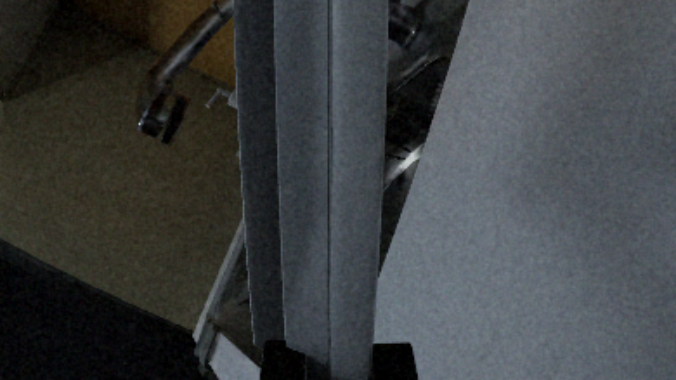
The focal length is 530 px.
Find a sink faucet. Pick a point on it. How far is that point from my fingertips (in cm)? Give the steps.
Where the fingertips would meet: pixel (334, 373), depth: about 9.2 cm
Sink faucet: pixel (153, 122), depth: about 56.3 cm
Forward = object depth - fingertip depth = 56.3 - 9.2 = 47.1 cm
Right of the fingertips: about -18.2 cm
Down from the fingertips: about -8.1 cm
Straight-line distance = sqrt(forward^2 + right^2 + down^2) = sqrt(47.1^2 + (-18.2)^2 + (-8.1)^2) = 51.1 cm
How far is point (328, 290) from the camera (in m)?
0.08
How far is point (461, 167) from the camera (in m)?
0.33
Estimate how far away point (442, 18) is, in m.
0.56
